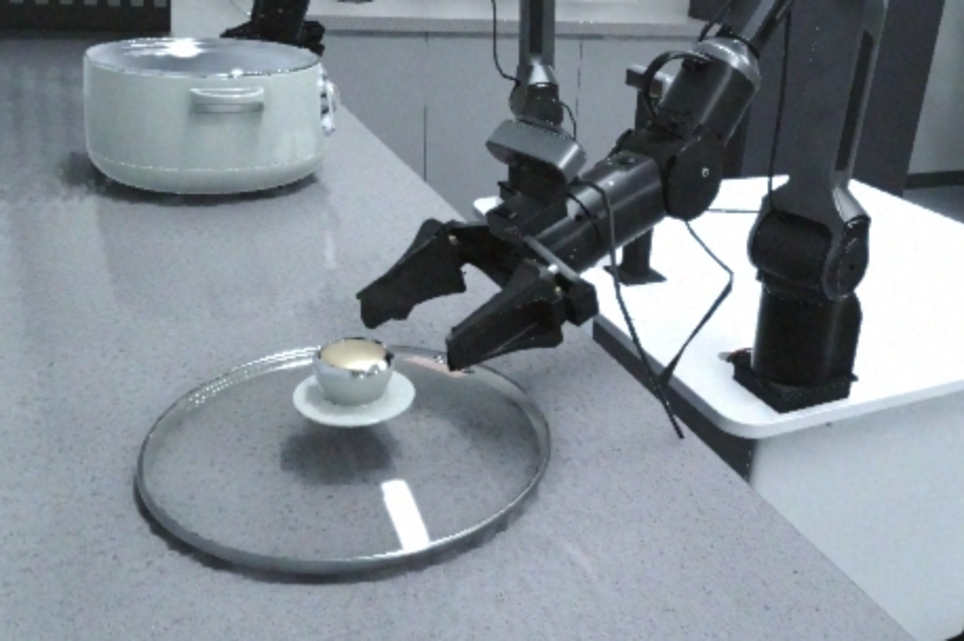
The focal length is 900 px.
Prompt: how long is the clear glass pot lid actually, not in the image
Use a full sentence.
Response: Judging from the image, the clear glass pot lid is about 22.8 cm long.

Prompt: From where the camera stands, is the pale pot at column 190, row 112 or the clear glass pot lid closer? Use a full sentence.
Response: Checking the pale pot at column 190, row 112 against the clear glass pot lid, the one with less depth is the clear glass pot lid.

